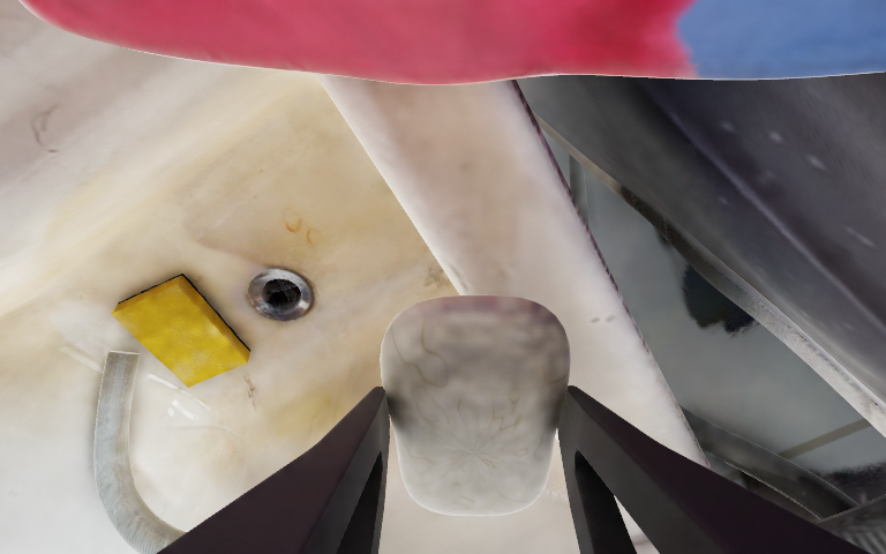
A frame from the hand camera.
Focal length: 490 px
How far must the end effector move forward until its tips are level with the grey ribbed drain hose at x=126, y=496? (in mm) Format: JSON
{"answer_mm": 198}
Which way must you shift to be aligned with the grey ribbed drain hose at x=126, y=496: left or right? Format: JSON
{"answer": "left"}
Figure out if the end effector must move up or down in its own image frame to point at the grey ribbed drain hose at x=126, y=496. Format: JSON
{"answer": "down"}
